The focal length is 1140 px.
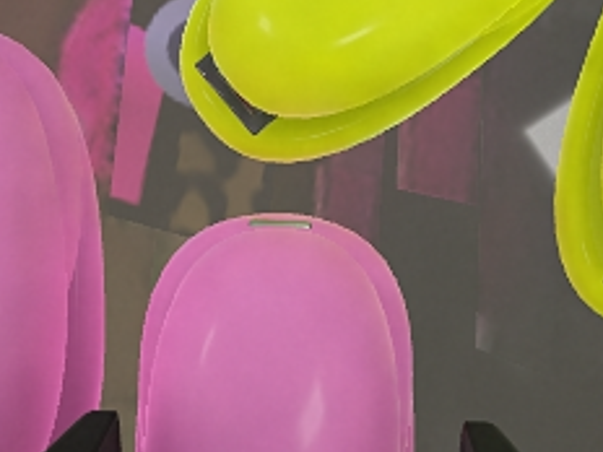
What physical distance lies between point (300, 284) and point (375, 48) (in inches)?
1.00

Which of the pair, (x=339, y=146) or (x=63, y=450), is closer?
(x=63, y=450)

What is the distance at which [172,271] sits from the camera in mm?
125

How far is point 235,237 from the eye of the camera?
123mm

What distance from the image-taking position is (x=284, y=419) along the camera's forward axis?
0.113m

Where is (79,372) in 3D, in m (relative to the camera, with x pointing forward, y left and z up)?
(0.130, 0.025, -0.016)

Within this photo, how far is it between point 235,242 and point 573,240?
0.039m

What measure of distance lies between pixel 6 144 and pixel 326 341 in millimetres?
39

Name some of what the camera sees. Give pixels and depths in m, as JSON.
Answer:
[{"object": "pink oval block", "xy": [261, 448], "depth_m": 0.112}]

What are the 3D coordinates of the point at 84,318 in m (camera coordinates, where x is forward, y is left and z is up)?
(0.130, 0.024, -0.010)

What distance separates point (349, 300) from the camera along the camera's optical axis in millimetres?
118

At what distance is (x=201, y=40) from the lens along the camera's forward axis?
0.132 meters

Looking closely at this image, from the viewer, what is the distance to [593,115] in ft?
0.429

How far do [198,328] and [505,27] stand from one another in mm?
50

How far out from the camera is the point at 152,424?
0.385 feet

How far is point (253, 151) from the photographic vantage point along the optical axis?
0.435ft

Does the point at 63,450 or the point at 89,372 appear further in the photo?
the point at 89,372

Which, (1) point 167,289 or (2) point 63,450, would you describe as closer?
(2) point 63,450
